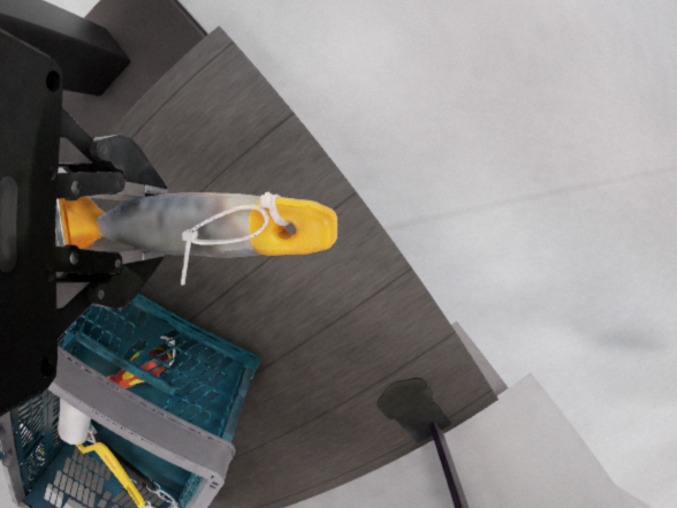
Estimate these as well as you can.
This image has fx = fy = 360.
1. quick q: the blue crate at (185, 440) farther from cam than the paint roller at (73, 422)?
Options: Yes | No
No
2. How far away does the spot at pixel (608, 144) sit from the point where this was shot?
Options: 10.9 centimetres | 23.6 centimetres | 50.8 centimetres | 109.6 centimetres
109.6 centimetres
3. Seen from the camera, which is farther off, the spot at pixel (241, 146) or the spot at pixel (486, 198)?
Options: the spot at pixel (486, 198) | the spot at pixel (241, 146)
the spot at pixel (486, 198)
